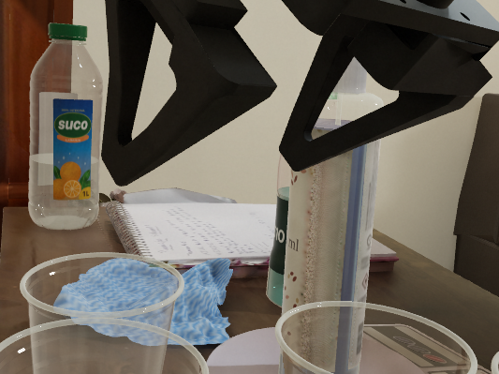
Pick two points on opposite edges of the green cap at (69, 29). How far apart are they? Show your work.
Physical span ≈ 4.1 cm
Opposite edges: (48, 28), (86, 31)
Span in pixels = sqrt((86 - 48)^2 + (31 - 28)^2) = 38 px
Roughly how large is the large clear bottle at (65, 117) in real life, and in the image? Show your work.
Physical span ≈ 21.8 cm
Opposite edges: (64, 229), (66, 36)
Span in pixels = sqrt((66 - 64)^2 + (229 - 36)^2) = 193 px
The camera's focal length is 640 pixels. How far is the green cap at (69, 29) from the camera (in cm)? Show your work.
Distance from the camera = focal length * physical span / span in pixels = 640 * 4.1 / 38 = 69.1 cm
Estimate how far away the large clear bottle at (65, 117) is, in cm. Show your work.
Distance from the camera = focal length * physical span / span in pixels = 640 * 21.8 / 193 = 72.3 cm
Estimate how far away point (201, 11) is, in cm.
16.0
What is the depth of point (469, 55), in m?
0.22
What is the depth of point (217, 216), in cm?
77.1
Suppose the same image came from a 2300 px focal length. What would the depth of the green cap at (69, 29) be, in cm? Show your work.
Distance from the camera = focal length * physical span / span in pixels = 2300 * 4.1 / 38 = 248.2 cm
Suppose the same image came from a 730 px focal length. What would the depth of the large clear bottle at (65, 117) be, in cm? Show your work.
Distance from the camera = focal length * physical span / span in pixels = 730 * 21.8 / 193 = 82.5 cm
